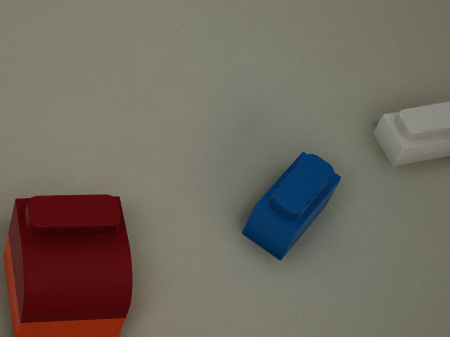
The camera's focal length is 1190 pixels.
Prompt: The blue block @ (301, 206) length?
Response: 3.5 cm

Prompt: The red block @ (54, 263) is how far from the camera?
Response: 32.8 cm

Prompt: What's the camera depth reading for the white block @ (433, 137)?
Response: 41.4 cm

